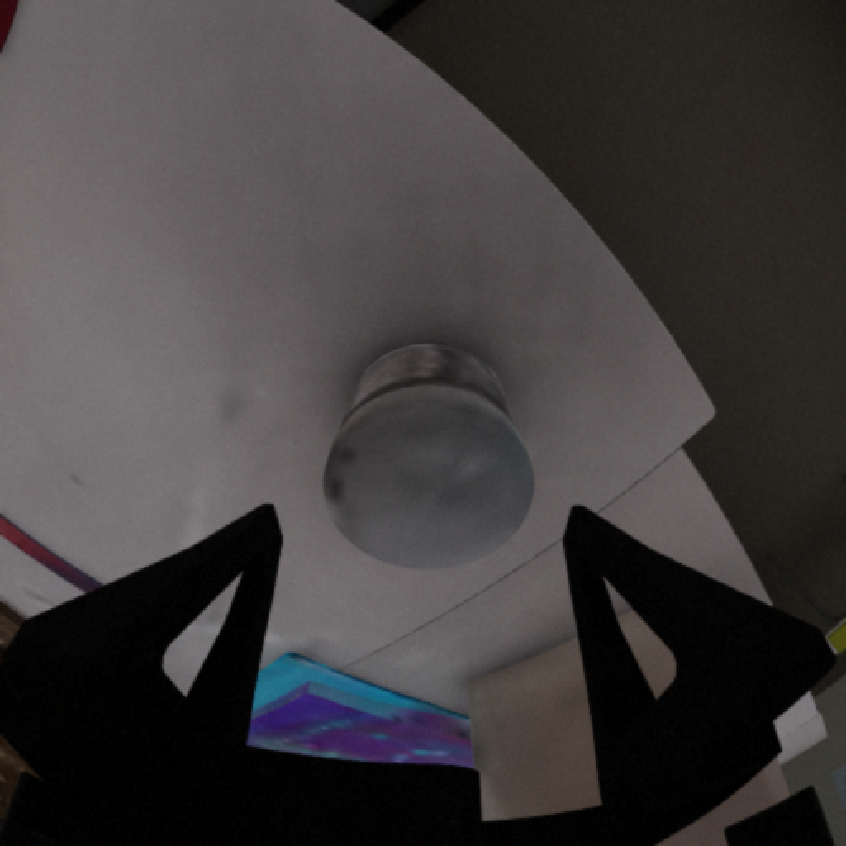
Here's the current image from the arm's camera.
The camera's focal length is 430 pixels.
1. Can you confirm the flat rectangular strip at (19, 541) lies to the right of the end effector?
Nope.
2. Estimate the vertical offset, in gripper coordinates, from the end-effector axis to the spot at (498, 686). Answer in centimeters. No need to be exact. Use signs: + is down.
20
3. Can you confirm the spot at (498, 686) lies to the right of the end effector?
Yep.
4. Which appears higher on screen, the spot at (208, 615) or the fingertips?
The fingertips.
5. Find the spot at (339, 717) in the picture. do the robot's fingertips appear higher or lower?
Higher.
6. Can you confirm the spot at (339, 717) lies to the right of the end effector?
Nope.
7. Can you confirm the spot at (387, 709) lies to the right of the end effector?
Nope.
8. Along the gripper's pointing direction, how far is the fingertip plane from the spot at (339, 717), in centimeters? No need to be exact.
5
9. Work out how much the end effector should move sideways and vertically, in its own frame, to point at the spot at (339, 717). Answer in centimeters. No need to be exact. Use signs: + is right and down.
(-7, 26)
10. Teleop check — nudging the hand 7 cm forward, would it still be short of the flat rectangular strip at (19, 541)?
Nope.
